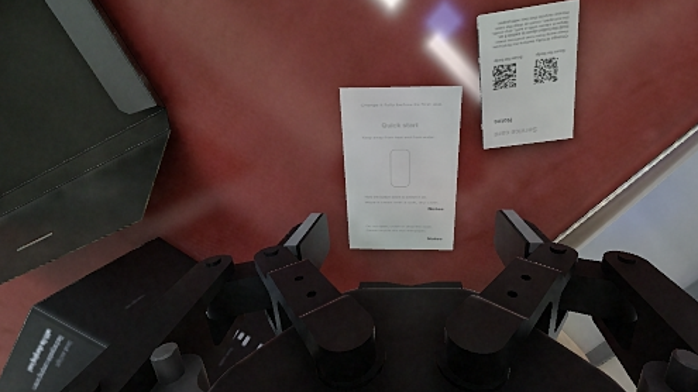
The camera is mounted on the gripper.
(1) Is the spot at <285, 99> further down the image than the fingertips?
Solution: No.
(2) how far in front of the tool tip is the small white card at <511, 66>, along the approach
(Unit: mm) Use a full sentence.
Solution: Looking down the gripper's axis, the fingertips are behind the small white card at <511, 66> by 33 mm.
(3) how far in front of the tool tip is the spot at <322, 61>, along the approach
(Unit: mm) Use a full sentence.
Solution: Looking down the gripper's axis, the fingertips are behind the spot at <322, 61> by 37 mm.
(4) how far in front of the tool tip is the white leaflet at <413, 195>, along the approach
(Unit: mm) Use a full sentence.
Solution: Looking down the gripper's axis, the fingertips are behind the white leaflet by 35 mm.
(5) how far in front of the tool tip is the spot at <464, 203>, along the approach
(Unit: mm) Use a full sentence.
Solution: Looking down the gripper's axis, the fingertips are behind the spot at <464, 203> by 37 mm.
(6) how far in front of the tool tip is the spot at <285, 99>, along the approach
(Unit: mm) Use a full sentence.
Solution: Looking down the gripper's axis, the fingertips are behind the spot at <285, 99> by 36 mm.
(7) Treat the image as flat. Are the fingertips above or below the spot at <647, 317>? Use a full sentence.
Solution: In the image, the fingertips are above the spot at <647, 317>.
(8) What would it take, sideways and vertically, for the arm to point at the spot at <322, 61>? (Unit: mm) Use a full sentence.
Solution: The lateral and vertical move bringing the gripper in line with the spot at <322, 61> is 52 mm to the left and 84 mm up.
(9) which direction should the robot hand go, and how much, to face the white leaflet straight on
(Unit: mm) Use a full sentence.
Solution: Lining the jaws up with the white leaflet requires a translation of 3 mm to the right and 5 mm up.
